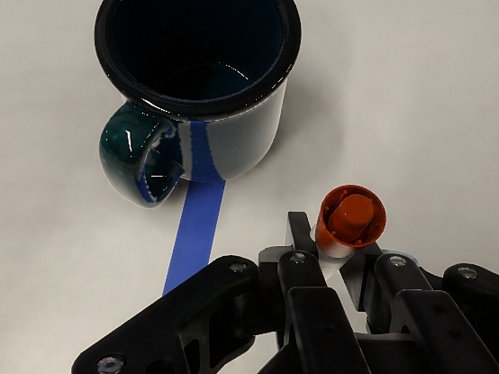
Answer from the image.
1. Where's the dark teal mug at (x=215, y=118) relative to you, gripper frame, all three ways? Give it in centimetres.
4.5 cm left, then 3.9 cm up, then 4.3 cm forward
